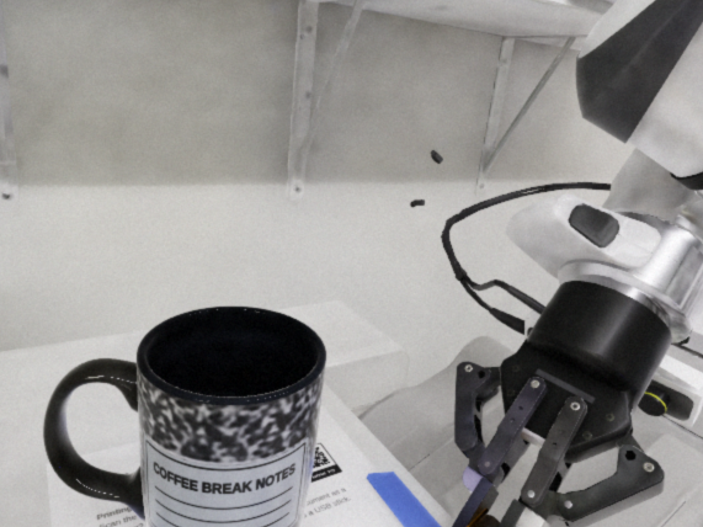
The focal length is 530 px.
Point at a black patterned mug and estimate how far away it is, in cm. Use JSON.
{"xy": [243, 474], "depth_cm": 22.1}
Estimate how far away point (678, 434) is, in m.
1.12
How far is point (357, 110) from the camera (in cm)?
84.6
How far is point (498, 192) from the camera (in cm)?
107.7
